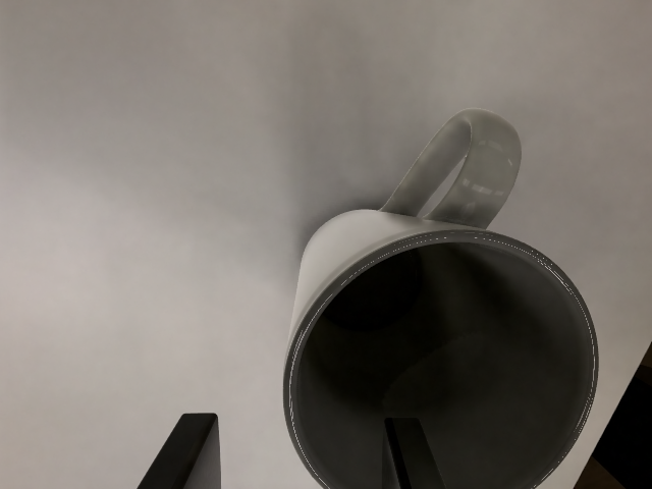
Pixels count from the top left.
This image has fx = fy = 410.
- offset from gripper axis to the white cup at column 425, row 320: 5.5 cm right and 1.5 cm down.
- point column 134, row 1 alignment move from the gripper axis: 8.7 cm left and 13.9 cm up.
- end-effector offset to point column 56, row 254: 13.7 cm left, 1.5 cm up and 13.7 cm forward.
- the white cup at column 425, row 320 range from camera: 20.4 cm.
